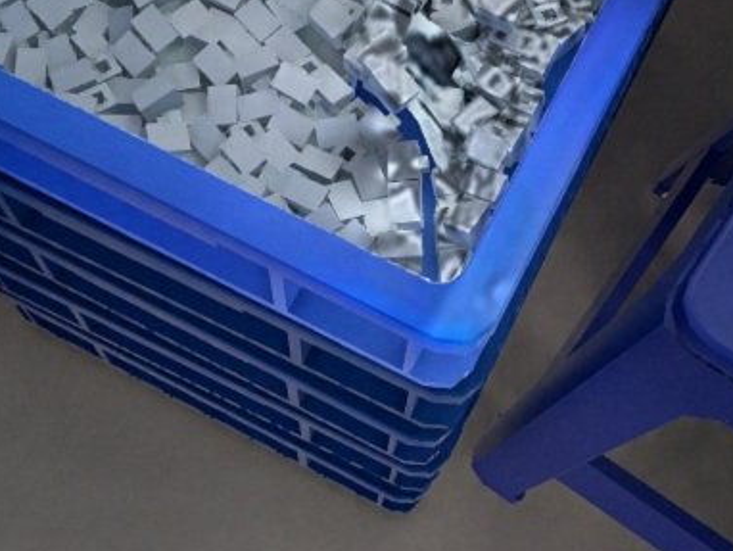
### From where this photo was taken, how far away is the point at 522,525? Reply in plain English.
4 ft from the camera.

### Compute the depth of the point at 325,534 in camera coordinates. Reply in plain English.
I'd estimate 4 ft.

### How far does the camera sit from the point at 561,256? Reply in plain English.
4 ft.

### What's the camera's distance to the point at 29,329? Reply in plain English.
4 ft.

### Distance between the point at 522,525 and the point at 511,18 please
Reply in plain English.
The distance is about 2 ft.

